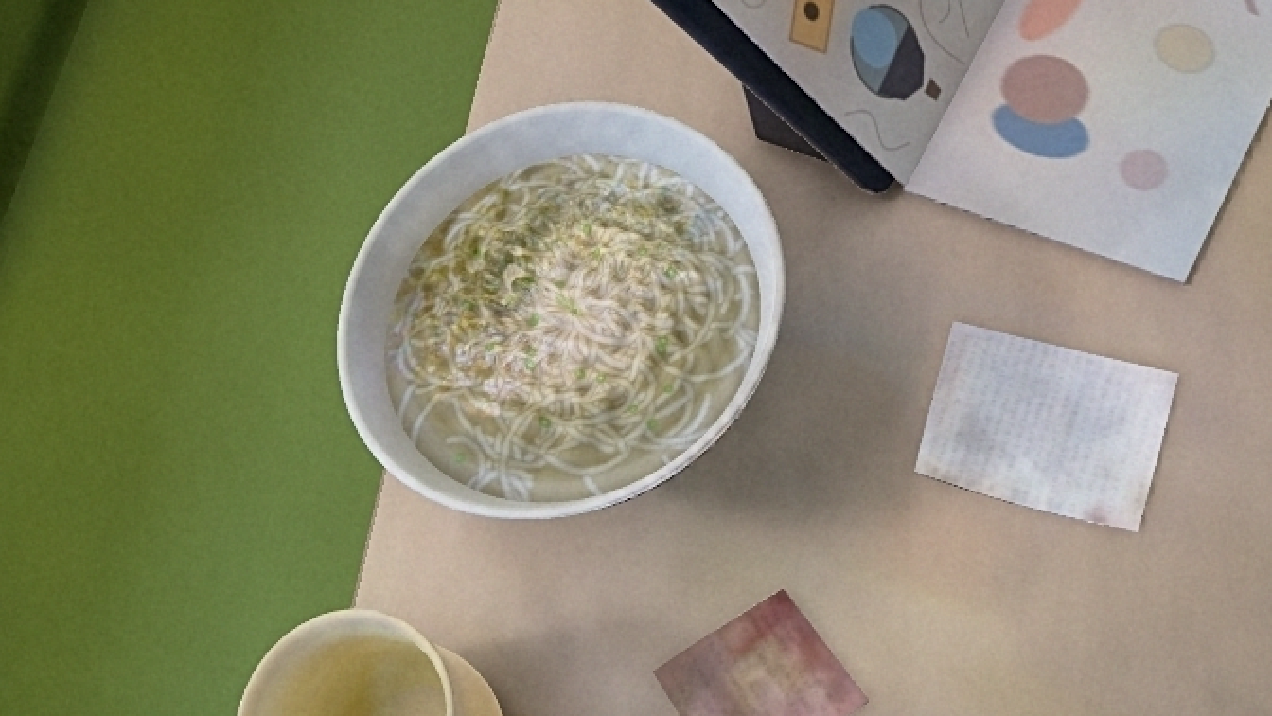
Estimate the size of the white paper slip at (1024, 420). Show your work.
Physical span ≈ 11.0 cm
Edges: (931, 397), (1158, 454)
Apparent span = √((1158 - 931)² + (454 - 397)²) = 234 px
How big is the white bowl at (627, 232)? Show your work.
Physical span ≈ 20.3 cm
Edges: (341, 310), (783, 310)
Apparent span = 783 - 341 = 442 px
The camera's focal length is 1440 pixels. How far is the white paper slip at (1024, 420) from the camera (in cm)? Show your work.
Distance = focal length × physical span / apparent span = 1440 × 11.0 / 234 = 67.7 cm
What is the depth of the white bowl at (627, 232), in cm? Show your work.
Distance = focal length × physical span / apparent span = 1440 × 20.3 / 442 = 66.1 cm
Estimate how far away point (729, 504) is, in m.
0.695
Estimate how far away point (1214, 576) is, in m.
0.646
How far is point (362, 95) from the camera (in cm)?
118.0
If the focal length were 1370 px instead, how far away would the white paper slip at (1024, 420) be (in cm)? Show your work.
Distance = focal length × physical span / apparent span = 1370 × 11.0 / 234 = 64.4 cm
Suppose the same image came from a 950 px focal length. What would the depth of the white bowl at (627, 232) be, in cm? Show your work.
Distance = focal length × physical span / apparent span = 950 × 20.3 / 442 = 43.6 cm
